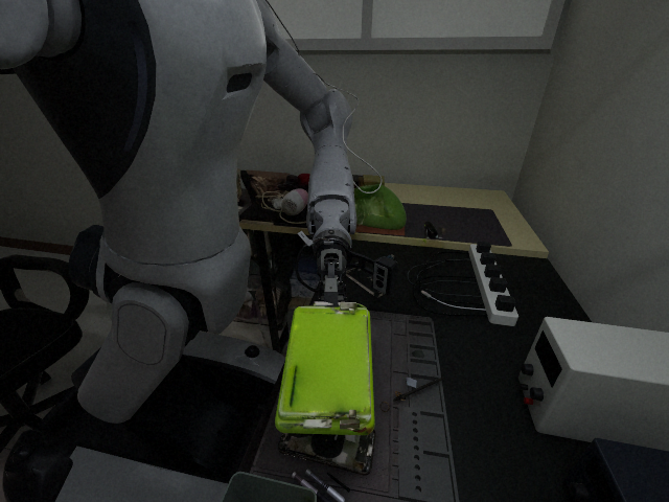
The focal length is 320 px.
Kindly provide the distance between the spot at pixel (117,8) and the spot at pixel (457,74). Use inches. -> approximately 52.4in
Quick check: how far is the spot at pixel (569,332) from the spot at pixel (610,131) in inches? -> approximately 26.0in
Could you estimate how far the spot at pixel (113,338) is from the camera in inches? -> approximately 23.5in
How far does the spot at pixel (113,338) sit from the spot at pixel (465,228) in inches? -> approximately 40.5in
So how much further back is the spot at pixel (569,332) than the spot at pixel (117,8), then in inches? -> approximately 8.1in
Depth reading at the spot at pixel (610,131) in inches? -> approximately 32.8in
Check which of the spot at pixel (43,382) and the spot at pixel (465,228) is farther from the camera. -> the spot at pixel (43,382)
